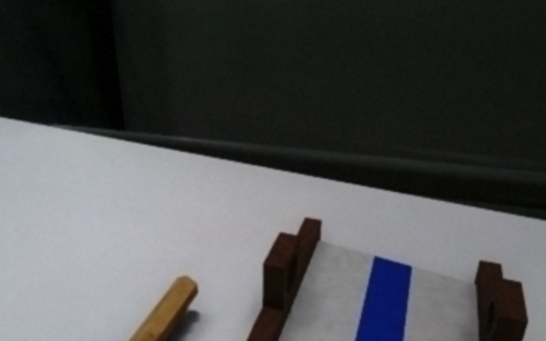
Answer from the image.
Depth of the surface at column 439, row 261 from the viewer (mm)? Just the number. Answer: 269
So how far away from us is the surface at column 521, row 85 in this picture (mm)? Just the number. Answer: 876
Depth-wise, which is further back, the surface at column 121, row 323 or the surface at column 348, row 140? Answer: surface at column 348, row 140
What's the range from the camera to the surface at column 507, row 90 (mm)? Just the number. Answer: 884
